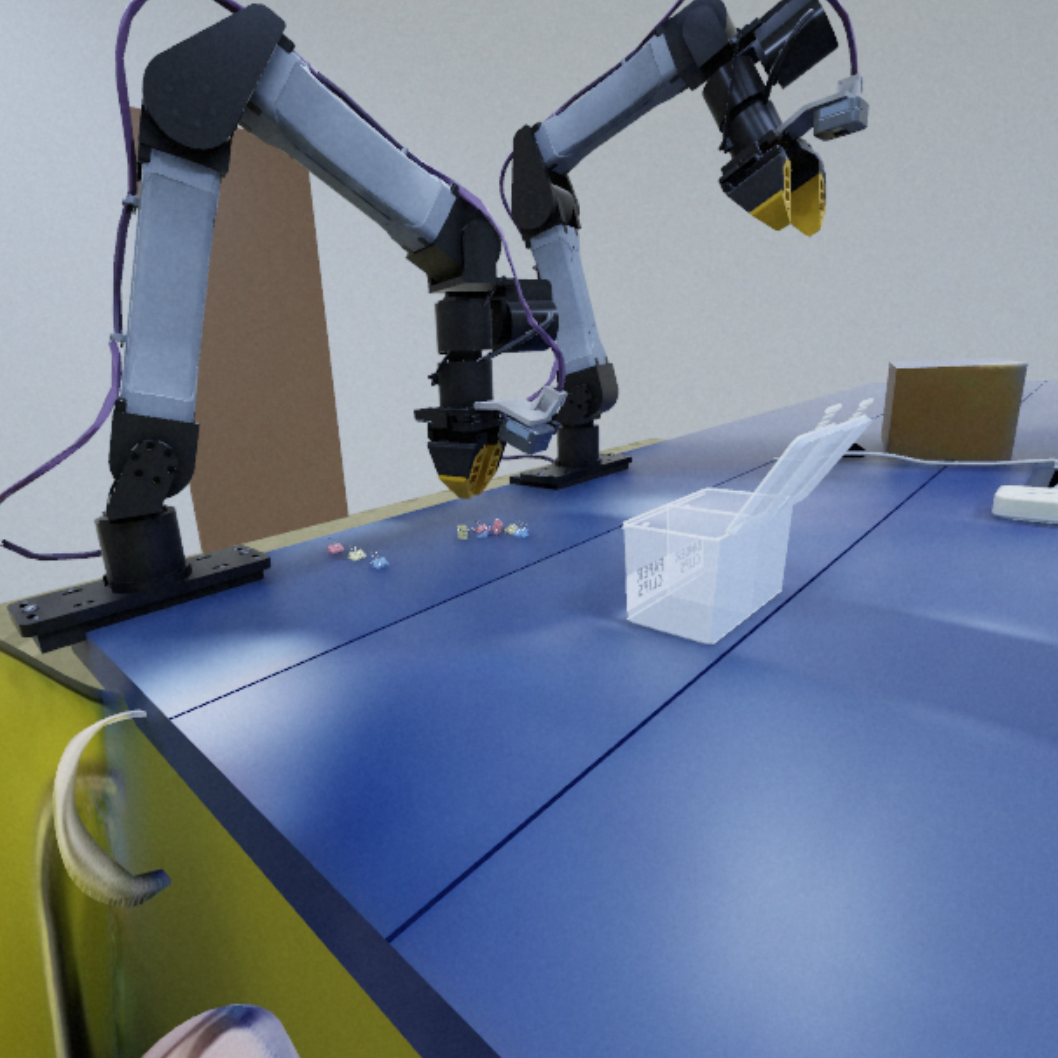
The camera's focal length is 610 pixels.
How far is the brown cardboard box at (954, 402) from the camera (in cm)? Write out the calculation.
Actual size ≈ 14.9 cm
Edge pixels: (954, 360), (954, 458)
Apparent size = 458 - 360 = 98 px
Depth = focal length × actual size / apparent size = 610 × 14.9 / 98 = 92.7 cm
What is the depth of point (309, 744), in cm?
31.7
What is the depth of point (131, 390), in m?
0.475
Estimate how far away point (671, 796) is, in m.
0.263
